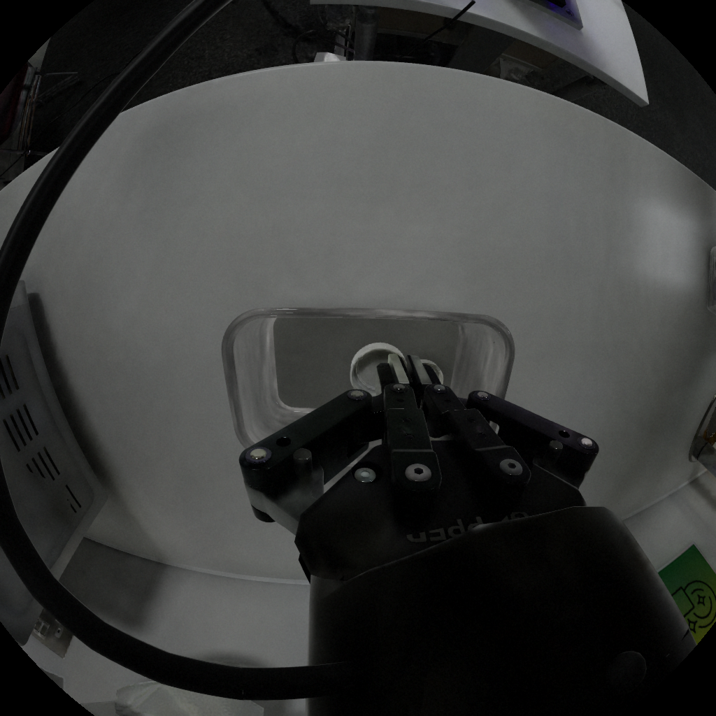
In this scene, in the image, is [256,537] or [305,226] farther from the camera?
[256,537]

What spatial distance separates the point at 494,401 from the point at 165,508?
0.39 metres

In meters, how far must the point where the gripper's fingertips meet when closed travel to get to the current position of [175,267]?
0.18

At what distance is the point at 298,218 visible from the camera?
0.19 meters

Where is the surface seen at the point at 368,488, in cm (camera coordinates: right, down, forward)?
(0.3, 3.4, 7.5)

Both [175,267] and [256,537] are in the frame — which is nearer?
[175,267]

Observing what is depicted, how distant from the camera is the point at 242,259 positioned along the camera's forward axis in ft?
0.65

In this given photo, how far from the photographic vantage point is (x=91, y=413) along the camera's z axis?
244 mm

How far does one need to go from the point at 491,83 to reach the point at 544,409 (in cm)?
28.9

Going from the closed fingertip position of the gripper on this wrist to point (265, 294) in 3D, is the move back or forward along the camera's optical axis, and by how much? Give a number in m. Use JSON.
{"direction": "forward", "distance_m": 0.039}

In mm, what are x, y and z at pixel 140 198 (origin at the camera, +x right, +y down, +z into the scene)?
(-168, -123, 173)

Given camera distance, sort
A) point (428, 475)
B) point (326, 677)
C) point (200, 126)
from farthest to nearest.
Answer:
point (200, 126) > point (428, 475) > point (326, 677)

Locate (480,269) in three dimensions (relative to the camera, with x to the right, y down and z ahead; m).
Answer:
(0.089, -0.065, 0.206)

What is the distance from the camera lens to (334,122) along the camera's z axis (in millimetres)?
164

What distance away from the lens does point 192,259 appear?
19.5 cm

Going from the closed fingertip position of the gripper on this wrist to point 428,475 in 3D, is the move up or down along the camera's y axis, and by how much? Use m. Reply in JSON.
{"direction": "down", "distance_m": 0.020}

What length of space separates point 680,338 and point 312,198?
1.483 ft

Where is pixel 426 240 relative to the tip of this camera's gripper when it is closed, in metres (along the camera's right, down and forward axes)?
(0.024, -0.089, 0.028)

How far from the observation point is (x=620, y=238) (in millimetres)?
193

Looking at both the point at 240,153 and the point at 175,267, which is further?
the point at 175,267

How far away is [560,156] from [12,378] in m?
0.52

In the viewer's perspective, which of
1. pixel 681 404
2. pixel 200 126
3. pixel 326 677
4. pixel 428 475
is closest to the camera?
pixel 326 677

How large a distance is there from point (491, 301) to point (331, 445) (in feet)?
0.57

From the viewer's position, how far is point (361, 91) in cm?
15.5

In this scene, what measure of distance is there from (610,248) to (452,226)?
162mm

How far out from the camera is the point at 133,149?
156mm

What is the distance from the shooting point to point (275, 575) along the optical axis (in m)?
0.35
